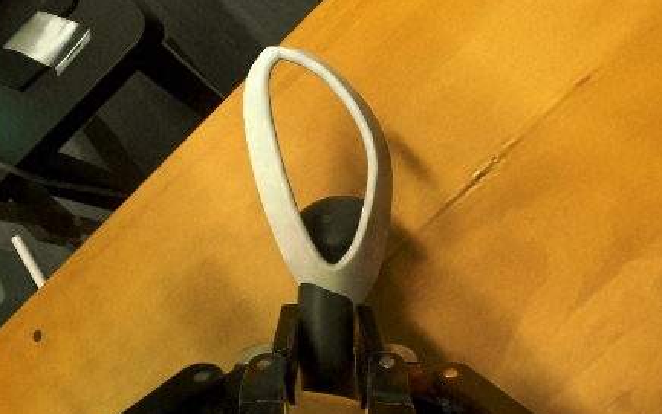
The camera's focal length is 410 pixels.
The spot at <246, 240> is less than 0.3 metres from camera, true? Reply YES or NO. YES
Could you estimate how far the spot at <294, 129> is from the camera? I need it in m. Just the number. 0.243
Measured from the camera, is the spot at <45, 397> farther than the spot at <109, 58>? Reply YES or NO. NO
